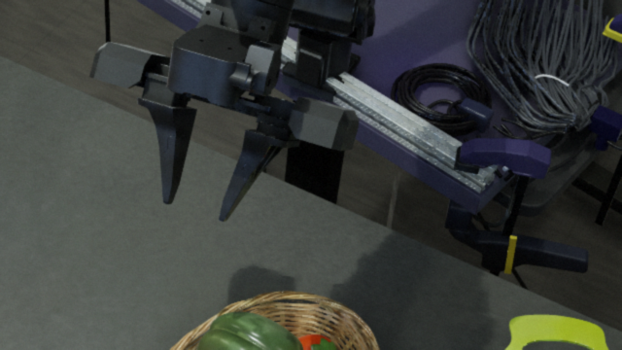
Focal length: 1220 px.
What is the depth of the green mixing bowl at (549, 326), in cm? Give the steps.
Physical size: about 8.1 cm
Edge pixels: (510, 332), (603, 332)
Apparent size = 603 - 510 = 93 px
Depth = focal length * physical size / apparent size = 1220 * 8.1 / 93 = 106.3 cm
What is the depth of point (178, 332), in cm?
108.8
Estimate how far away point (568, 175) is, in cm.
127.2
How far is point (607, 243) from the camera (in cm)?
243.9
